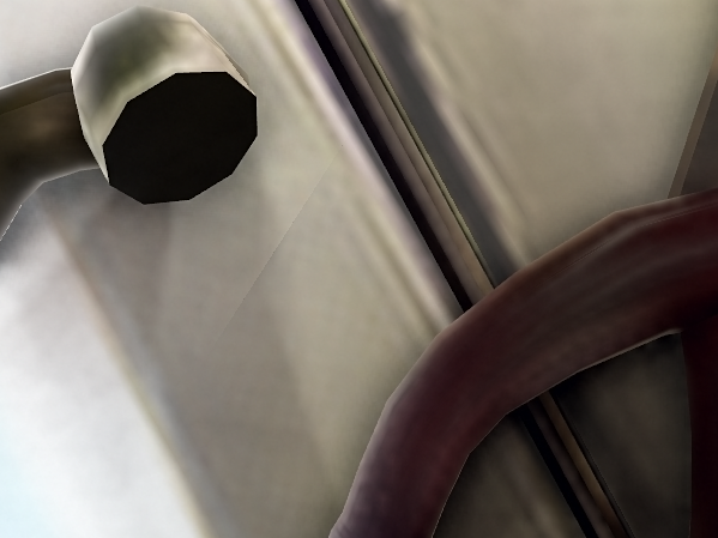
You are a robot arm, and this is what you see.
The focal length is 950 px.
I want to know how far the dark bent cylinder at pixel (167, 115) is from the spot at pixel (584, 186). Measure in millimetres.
53 mm
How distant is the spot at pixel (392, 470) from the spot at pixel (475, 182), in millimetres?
35 mm
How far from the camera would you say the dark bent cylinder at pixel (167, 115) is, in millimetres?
82 mm
